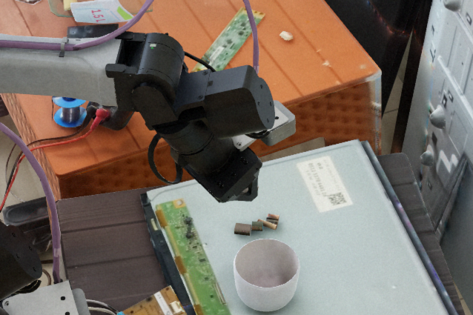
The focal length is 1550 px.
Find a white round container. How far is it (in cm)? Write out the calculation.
Location: (266, 259)
Edge pixels: (266, 238), (266, 311)
Apparent span = 311 - 238 = 73 px
Physical span ≈ 8.9 cm
Distance from the camera = focal length · physical span / apparent span = 1550 · 8.9 / 73 = 189.0 cm
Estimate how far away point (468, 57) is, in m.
2.168
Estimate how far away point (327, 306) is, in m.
1.889
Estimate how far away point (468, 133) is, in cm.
221.6
